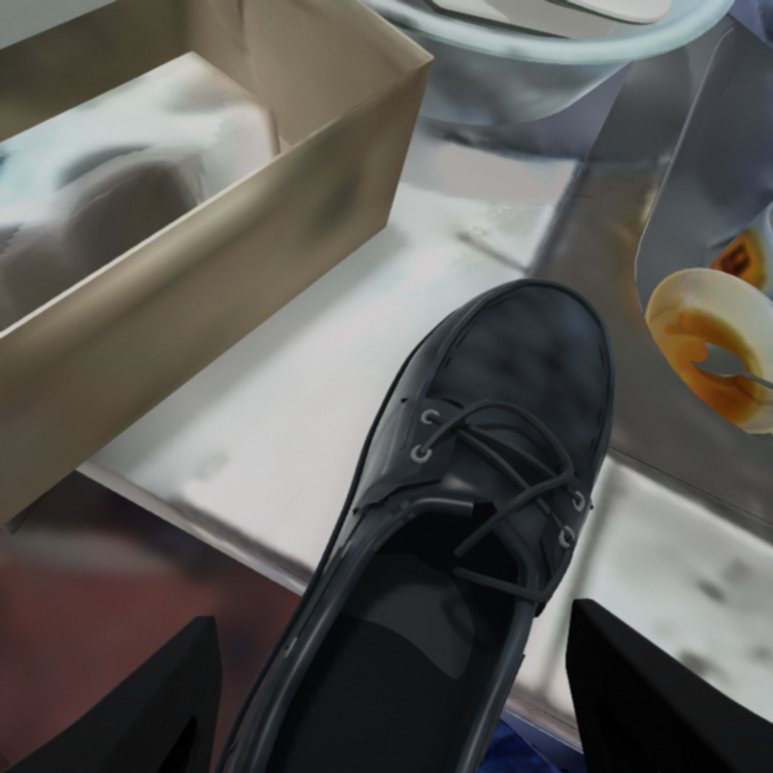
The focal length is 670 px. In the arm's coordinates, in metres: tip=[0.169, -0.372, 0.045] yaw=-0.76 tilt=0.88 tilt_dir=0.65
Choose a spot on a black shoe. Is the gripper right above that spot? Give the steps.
Black shoe: pixel (465, 532)
Going straight down, the gripper lands at: (308, 683)
Gap right in the image: about 0.062 m
Gap up in the image: about 0.055 m
Image right, in the arm's axes = (cos(yaw), sin(yaw)) = (cos(-0.76), sin(-0.76)) = (0.725, -0.689)
Image up, in the arm's axes = (-sin(yaw), cos(yaw)) = (0.689, 0.725)
Move = gap right * image right + gap up * image up = 0.062 * (0.725, -0.689) + 0.055 * (0.689, 0.725) = (0.083, -0.003) m
Target = tip + move = (0.169, -0.372) + (0.083, -0.003) = (0.252, -0.375) m
Distance to move = sqrt(0.083^2 + (-0.003)^2) = 0.083 m
Lined up (within 0.02 m)? 0.083 >= 0.02, so no
